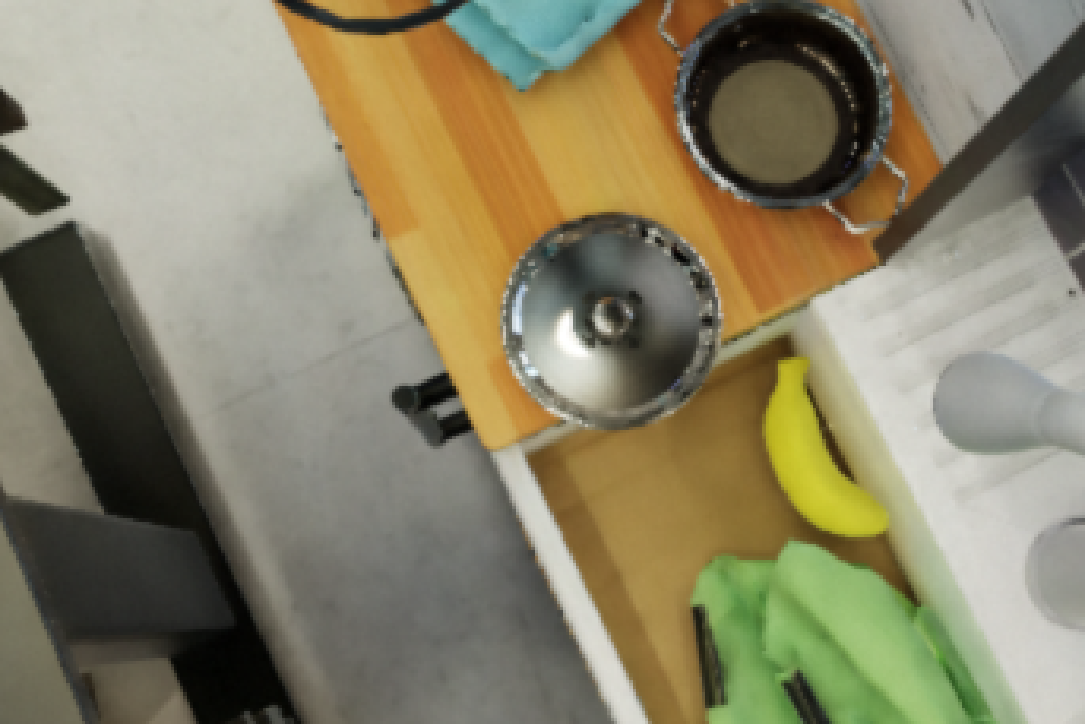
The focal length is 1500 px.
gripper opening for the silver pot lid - 9.8 centimetres.
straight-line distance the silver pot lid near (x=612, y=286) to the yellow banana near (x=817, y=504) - 15.7 centimetres.
